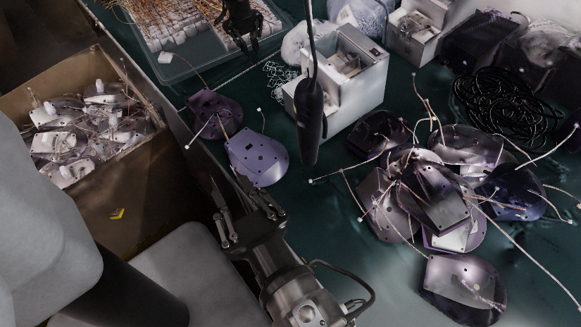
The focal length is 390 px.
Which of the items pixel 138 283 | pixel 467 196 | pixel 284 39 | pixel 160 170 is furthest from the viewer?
pixel 160 170

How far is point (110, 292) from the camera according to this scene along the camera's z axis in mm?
765

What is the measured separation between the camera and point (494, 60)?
2.898 ft

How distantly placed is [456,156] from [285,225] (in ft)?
1.350

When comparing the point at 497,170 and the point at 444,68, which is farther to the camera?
the point at 444,68

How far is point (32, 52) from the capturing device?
2219mm

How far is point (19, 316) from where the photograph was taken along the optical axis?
57.9 cm

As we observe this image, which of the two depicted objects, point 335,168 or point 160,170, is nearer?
point 335,168

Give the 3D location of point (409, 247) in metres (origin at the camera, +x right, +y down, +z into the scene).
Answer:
(0.212, 0.147, 0.689)

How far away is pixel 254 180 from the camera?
0.779 m

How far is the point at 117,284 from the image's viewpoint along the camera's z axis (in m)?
0.778

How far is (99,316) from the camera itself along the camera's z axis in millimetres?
783

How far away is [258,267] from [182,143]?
141.5cm

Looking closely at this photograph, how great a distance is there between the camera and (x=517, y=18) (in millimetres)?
914

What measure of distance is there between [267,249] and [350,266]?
10.55 inches

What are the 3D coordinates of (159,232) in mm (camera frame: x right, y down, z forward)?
(-424, 223, 1337)

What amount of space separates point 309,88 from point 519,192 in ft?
1.406

